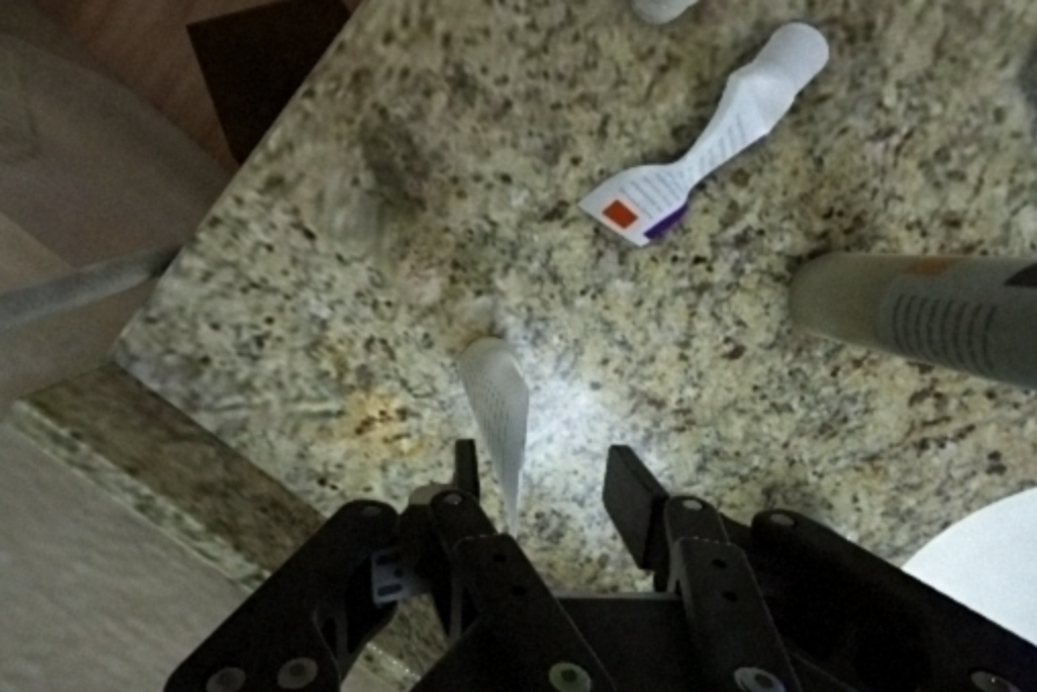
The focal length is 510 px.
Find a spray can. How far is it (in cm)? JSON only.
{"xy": [842, 294], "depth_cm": 27.6}
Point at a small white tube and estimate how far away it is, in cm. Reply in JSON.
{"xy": [797, 60], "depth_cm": 25.6}
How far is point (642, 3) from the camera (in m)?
0.266
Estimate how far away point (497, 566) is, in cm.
9.1
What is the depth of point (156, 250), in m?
0.325
